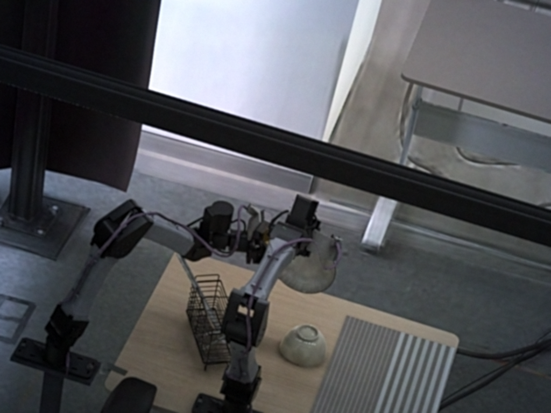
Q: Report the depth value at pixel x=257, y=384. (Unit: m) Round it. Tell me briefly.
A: From the lens, pixel x=257, y=384 is about 4.3 metres away.
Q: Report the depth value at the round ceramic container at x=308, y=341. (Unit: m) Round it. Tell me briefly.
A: From the lens, the round ceramic container at x=308, y=341 is about 4.6 metres away.
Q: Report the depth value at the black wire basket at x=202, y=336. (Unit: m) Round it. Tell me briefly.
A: From the lens, the black wire basket at x=202, y=336 is about 4.5 metres away.
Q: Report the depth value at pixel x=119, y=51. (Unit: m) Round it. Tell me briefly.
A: From the lens, pixel x=119, y=51 is about 5.5 metres away.
